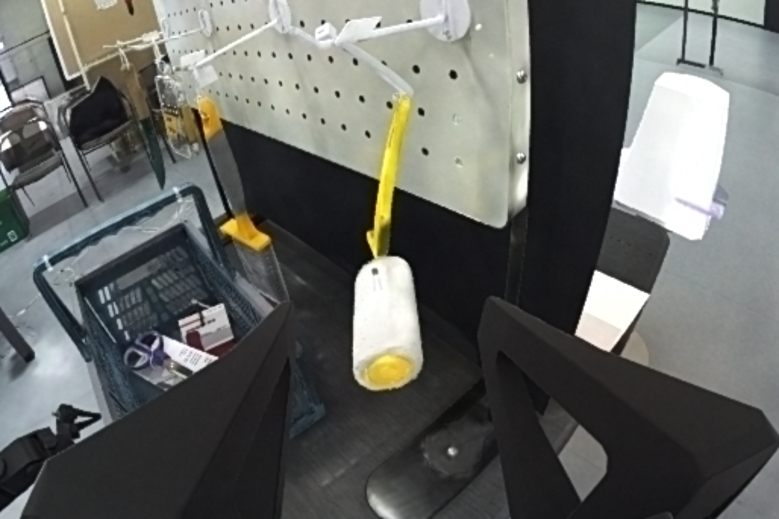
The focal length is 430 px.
**Question:** Should you shift left or right to be lined up with the blue basket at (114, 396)? Answer in a sentence.
**Answer:** I'm going with left.

**Question:** How far is the blue basket from the tool's pointing line, up or down, in the wrist camera image? Answer in a sentence.
**Answer:** Offset is 270 mm down.

**Question:** In the gripper's own coordinates, how far up or down is the surface at (455, 61) from its approach axis? Answer in a sentence.
**Answer:** Jog 49 mm up.

**Question:** To get my fingers lined up with the surface at (455, 61), which way and how far do I move sideways? Tell me briefly.
**Answer:** Should be 53 mm to the right.

**Question:** State the lateral offset of the surface at (458, 69) with respect to the gripper tips. Tell me briefly.
**Answer:** Just about 55 mm to the right.

**Question:** I need the approach-axis distance from the fingertips to the blue basket. Answer in a sentence.
**Answer:** I'd say 171 mm.

**Question:** After a 200 mm push forward along its pointing axis, is the end effector still shy of the yellow handled paint roller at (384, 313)? (yes/no)
**Answer:** no

**Question:** The surface at (458, 69) relative to the end effector axis, up/down, as seen from the wrist camera? Answer in a sentence.
**Answer:** Move 45 mm up.

